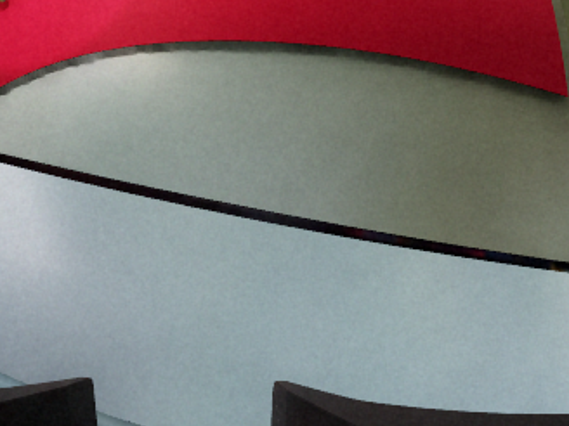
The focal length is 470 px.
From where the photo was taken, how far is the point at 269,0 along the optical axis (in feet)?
0.622

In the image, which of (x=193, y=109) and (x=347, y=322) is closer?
(x=347, y=322)

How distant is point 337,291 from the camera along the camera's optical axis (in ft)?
0.517

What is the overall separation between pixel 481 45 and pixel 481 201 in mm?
71

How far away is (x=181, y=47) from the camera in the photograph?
185 millimetres

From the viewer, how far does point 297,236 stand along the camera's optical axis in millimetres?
163

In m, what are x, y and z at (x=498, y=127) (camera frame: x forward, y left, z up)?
(0.177, -0.089, 0.032)

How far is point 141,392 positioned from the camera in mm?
145

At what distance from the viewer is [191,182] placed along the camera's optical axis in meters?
0.167

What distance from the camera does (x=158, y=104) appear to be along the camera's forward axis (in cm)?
17.7

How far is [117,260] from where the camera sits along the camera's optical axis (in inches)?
6.23

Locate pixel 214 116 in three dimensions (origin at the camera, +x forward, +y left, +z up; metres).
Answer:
(0.175, 0.027, 0.037)

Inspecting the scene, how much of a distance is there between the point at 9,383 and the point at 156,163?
0.101 meters

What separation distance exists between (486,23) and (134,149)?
16.4cm

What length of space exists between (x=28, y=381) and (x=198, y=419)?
6.2cm

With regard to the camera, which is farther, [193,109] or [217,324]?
[193,109]

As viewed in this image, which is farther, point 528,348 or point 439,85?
point 439,85

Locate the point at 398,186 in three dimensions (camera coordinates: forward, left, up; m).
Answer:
(0.169, -0.042, 0.009)

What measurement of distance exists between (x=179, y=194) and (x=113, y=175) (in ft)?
0.088

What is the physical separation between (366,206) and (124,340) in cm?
9.6

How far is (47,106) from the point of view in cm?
17.5
